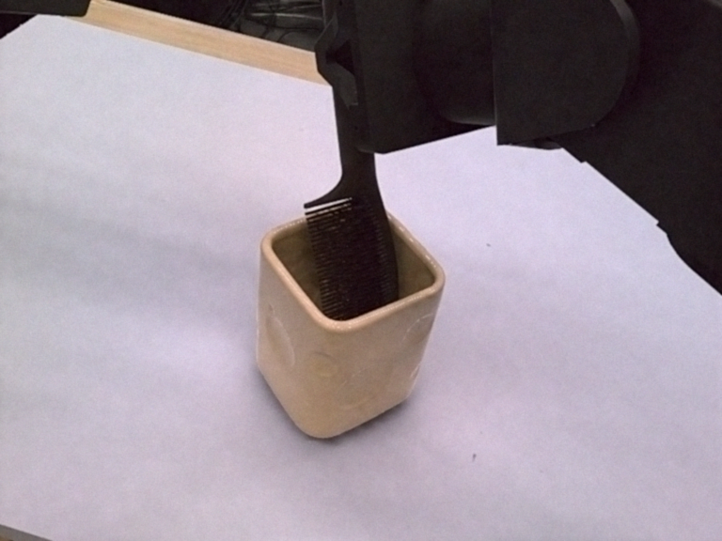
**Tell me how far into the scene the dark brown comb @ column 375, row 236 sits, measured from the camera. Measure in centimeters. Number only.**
37.7

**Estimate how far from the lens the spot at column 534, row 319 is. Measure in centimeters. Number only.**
49.9

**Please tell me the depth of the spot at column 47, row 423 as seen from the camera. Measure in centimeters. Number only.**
38.8

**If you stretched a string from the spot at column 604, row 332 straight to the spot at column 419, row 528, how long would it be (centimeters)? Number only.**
21.7

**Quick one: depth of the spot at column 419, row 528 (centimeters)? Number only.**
37.4

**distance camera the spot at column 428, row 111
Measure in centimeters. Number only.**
26.2

